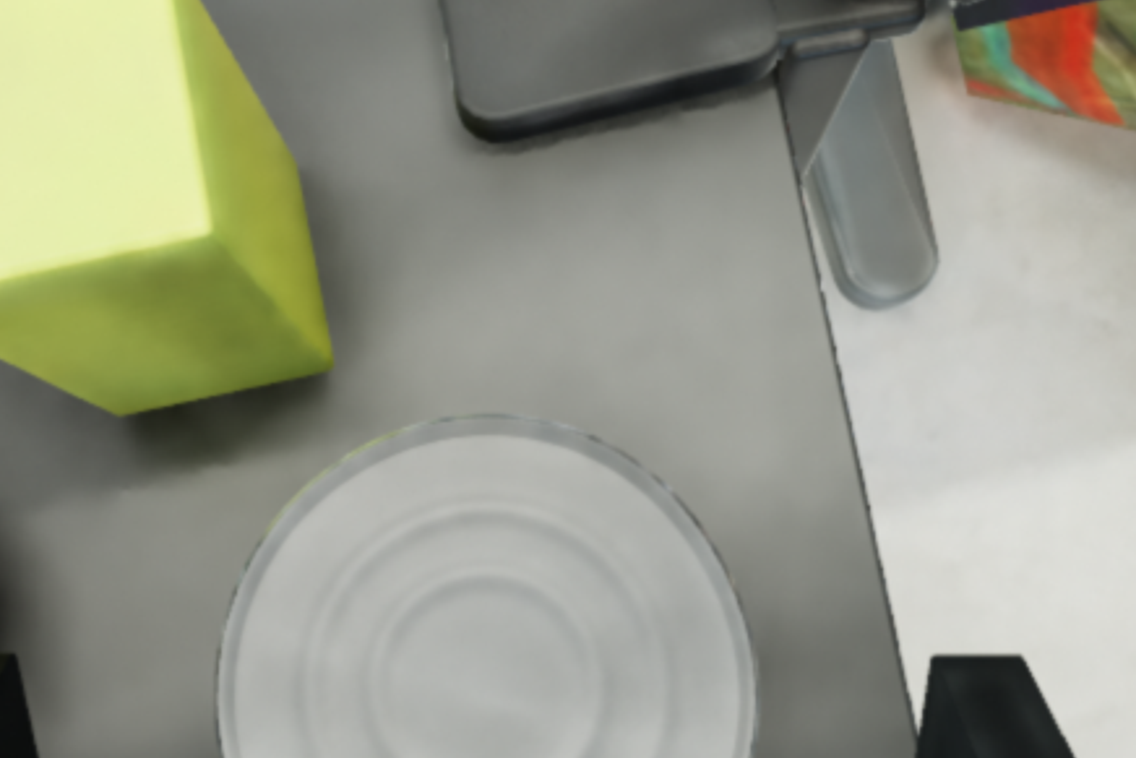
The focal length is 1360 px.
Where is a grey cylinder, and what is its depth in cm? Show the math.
Pixel: (452, 605)
Edge pixels: (213, 682), (758, 682)
Span in pixels = 758 - 213 = 545 px
Physical span ≈ 4.3 cm
Depth = focal length * physical span / span in pixels = 1360 * 4.3 / 545 = 10.7 cm
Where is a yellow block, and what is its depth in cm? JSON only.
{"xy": [22, 144], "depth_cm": 11.7}
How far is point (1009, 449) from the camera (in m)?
0.89
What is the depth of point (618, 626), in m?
0.11
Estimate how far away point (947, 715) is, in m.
0.10
